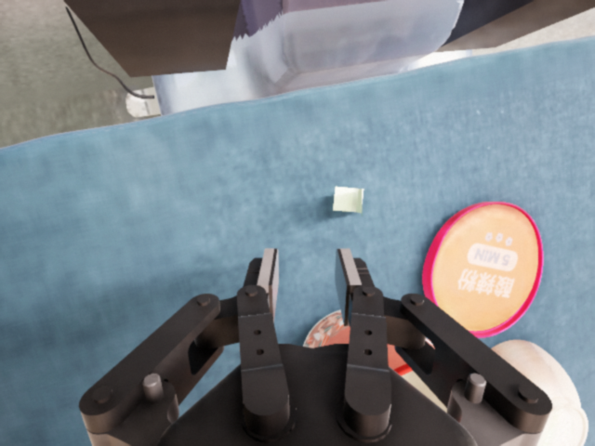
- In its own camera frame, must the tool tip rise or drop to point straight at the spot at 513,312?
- Down.
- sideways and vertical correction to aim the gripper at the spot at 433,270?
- Right 4.4 inches / down 2.4 inches.
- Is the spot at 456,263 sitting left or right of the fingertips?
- Right.
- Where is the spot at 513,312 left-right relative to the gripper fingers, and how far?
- Right 7.7 inches.
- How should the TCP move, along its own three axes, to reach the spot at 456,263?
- Right 5.2 inches / down 2.3 inches / forward 4.2 inches.
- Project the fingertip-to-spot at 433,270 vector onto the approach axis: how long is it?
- 3.9 inches.
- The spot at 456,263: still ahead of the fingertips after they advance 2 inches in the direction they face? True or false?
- True.
